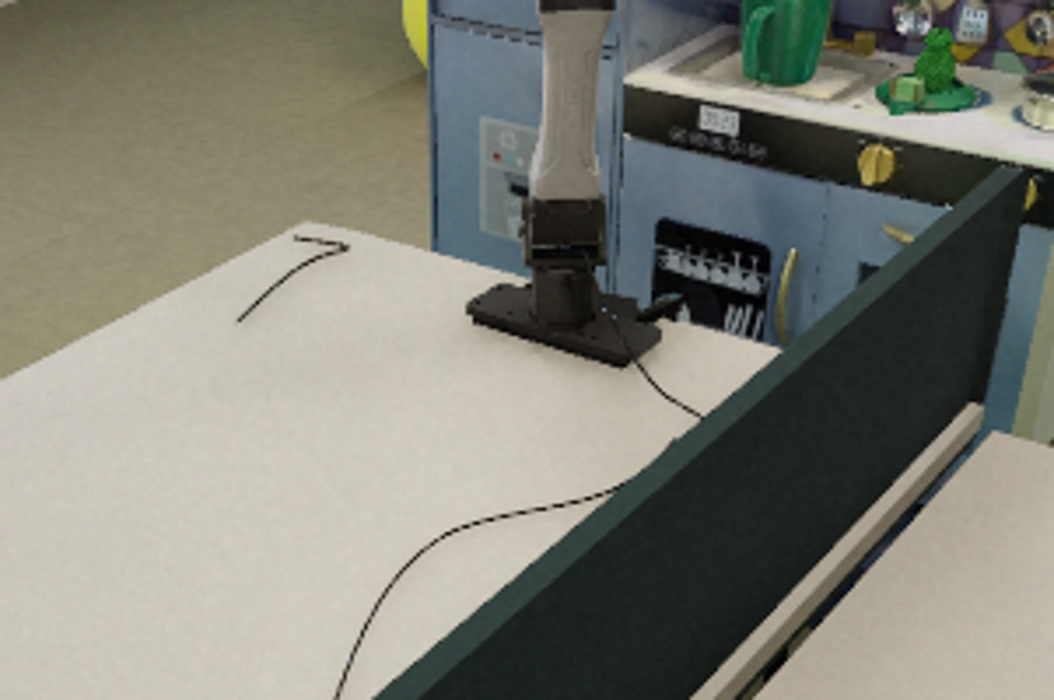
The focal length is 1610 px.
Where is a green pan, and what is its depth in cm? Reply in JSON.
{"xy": [887, 92], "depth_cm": 171.4}
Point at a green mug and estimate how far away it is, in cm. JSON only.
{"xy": [786, 1], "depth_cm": 172.3}
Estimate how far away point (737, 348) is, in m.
1.607
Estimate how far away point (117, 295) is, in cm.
349.3
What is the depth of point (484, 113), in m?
1.971
